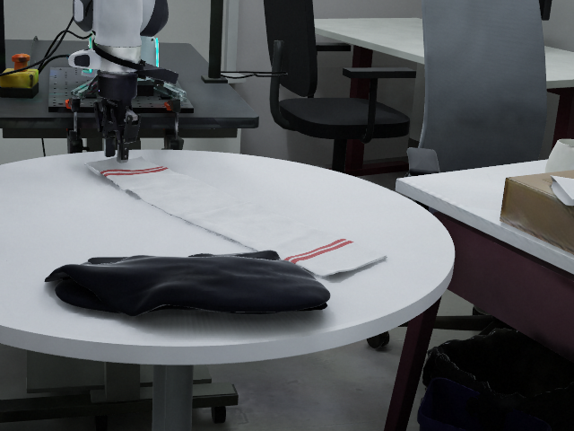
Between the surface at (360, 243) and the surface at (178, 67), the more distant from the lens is the surface at (178, 67).
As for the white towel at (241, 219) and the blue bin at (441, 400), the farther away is the blue bin.
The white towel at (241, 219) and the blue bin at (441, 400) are 0.61 meters apart.
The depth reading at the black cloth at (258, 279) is 1.23 meters.
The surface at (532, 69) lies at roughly 2.62 meters from the camera.
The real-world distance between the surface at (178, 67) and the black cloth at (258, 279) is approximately 1.45 meters.
